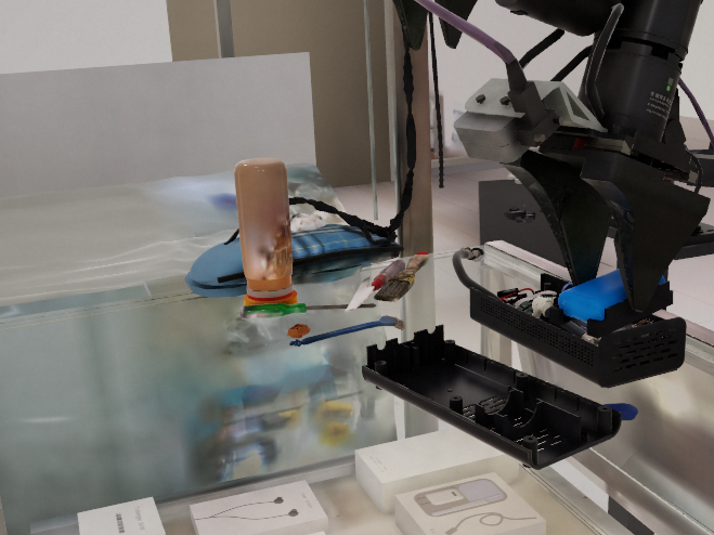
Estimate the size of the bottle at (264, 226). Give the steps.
Actual span ≈ 13.8 cm
Endpoints: (259, 158), (270, 300)
Apparent span = √((270 − 259)² + (300 − 158)²) = 142 px
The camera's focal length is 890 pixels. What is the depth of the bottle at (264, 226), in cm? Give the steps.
Depth = focal length × actual span / apparent span = 890 × 13.8 / 142 = 86.5 cm
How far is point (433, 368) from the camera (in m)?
0.714
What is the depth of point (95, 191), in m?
1.846
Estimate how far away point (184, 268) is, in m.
1.274
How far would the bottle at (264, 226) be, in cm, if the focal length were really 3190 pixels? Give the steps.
Depth = focal length × actual span / apparent span = 3190 × 13.8 / 142 = 310.0 cm
